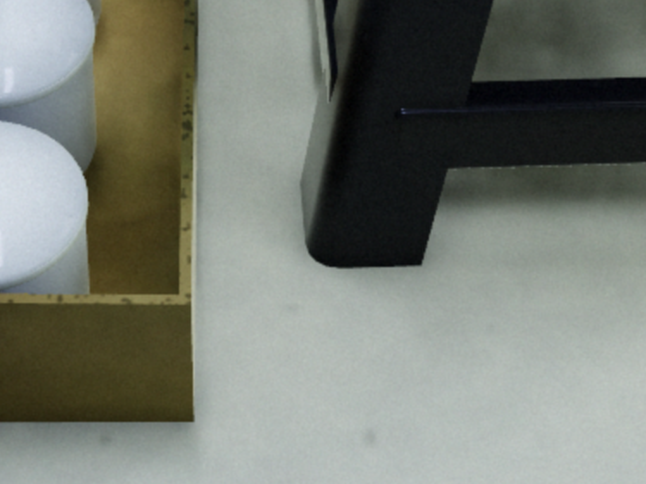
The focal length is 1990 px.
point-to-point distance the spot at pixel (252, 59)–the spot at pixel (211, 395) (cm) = 21.0
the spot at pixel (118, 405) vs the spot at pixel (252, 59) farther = spot at pixel (252, 59)
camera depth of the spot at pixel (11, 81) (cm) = 88.5
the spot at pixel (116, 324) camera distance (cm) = 82.2
